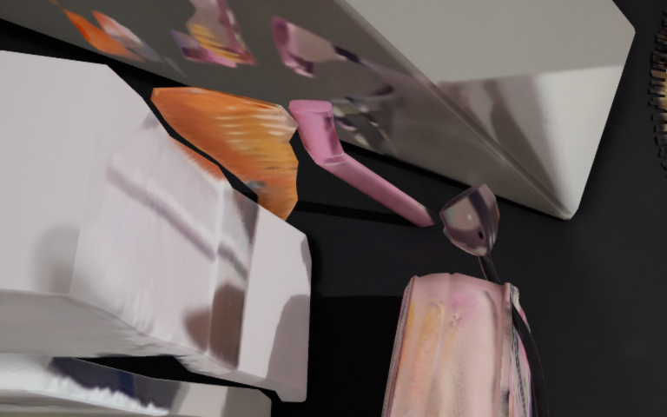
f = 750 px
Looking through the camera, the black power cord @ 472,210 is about 0.288 meters away.
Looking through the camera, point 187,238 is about 0.291 meters away.
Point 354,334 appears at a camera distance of 0.405 meters.
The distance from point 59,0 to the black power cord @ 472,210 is 0.285 meters.
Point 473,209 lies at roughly 0.288 meters from the camera.
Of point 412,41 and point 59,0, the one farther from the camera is point 59,0.
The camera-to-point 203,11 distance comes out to 0.382 meters.
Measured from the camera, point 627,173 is 0.436 meters away.
